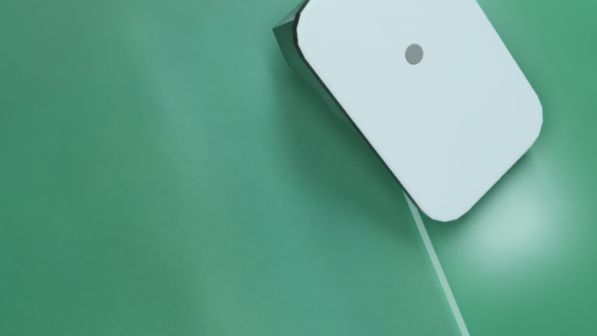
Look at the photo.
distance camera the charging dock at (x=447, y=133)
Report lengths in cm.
About 21.6cm
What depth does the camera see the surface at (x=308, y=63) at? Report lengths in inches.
About 7.9in
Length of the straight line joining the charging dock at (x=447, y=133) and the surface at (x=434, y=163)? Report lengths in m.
About 0.009m
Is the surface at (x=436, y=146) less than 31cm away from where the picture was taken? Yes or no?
Yes
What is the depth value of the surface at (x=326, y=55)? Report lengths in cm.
About 20.0cm
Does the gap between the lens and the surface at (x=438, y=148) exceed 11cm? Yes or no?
Yes
